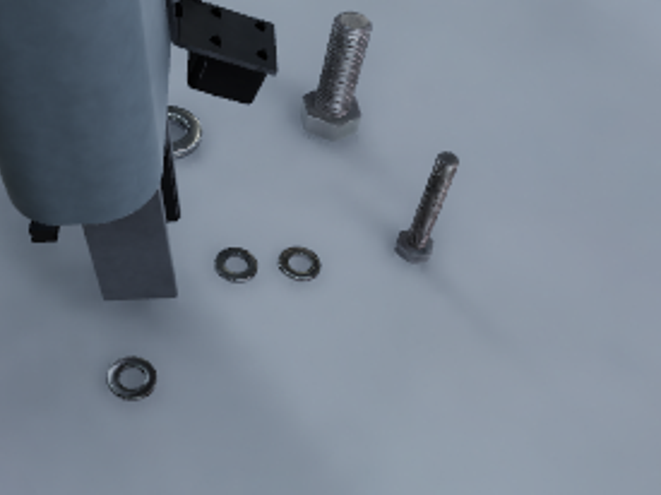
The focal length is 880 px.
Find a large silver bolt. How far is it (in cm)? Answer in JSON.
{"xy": [325, 109], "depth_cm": 46.0}
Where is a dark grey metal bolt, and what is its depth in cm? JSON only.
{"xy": [424, 222], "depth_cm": 39.6}
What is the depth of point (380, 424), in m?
0.348
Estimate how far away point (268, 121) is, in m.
0.472
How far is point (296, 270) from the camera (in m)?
0.400
